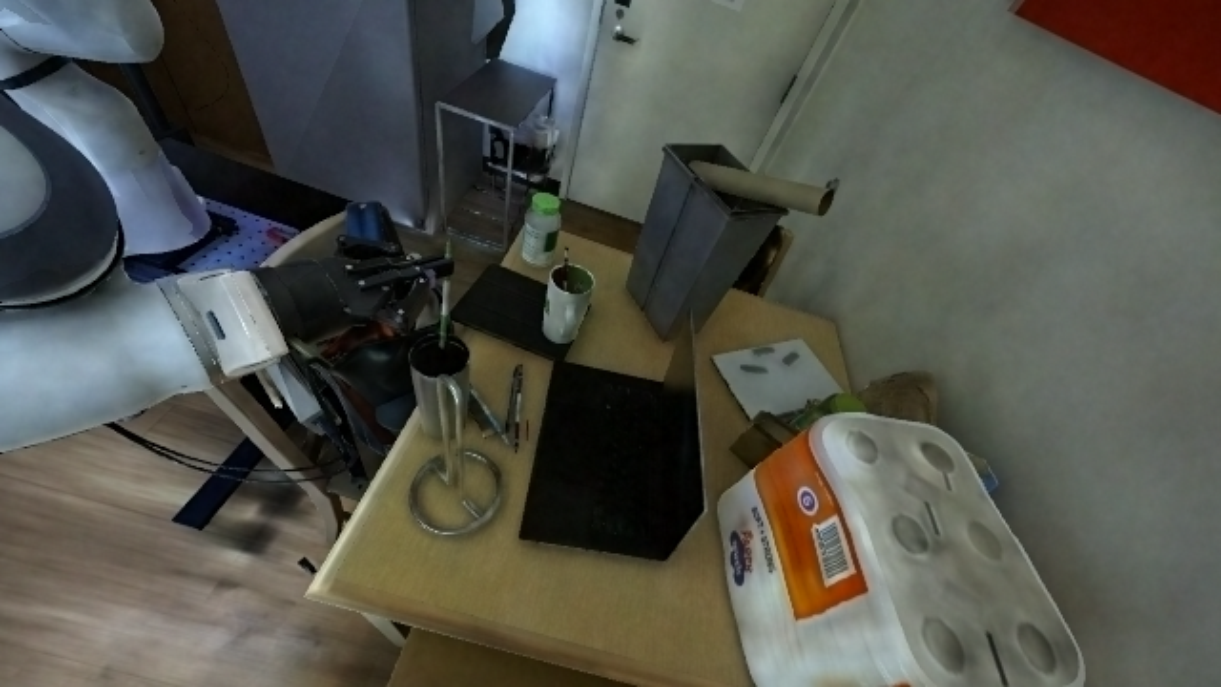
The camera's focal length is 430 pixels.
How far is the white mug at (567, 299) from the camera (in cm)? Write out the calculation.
True span ~ 15.9 cm
Endpoints: (559, 343), (575, 265)
Span in the image = sqrt((575 - 559)**2 + (343 - 265)**2) = 80 px
Distance = focal length * true span / span in the image = 430 * 15.9 / 80 = 85.5 cm
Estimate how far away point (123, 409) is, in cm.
29.4
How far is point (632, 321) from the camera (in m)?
1.006
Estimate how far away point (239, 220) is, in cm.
86.5
